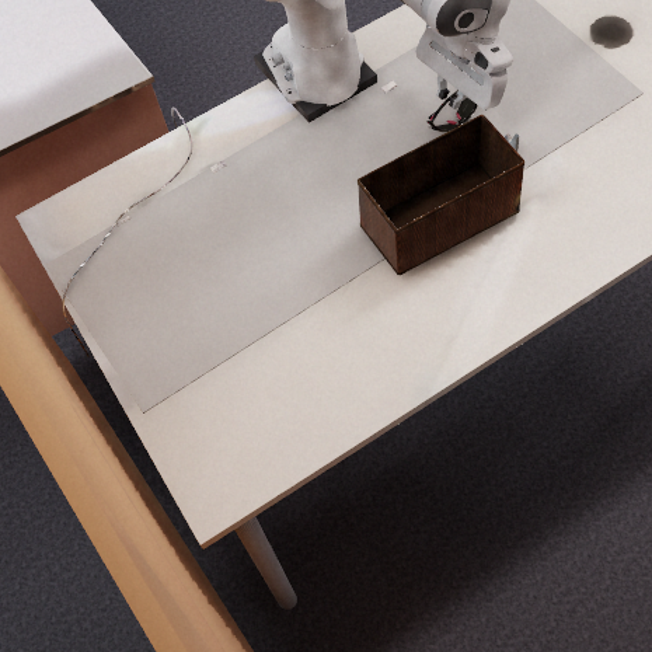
estimated depth of the dark brown wooden bin @ (x=422, y=204): 1.88 m
depth of pixel (x=16, y=20): 2.25 m
pixel (x=6, y=560) distance from lens: 2.39 m
distance between pixel (x=90, y=132) and the dark brown wooden bin @ (x=422, y=204): 0.80 m
distance camera to pixel (x=90, y=132): 2.20 m
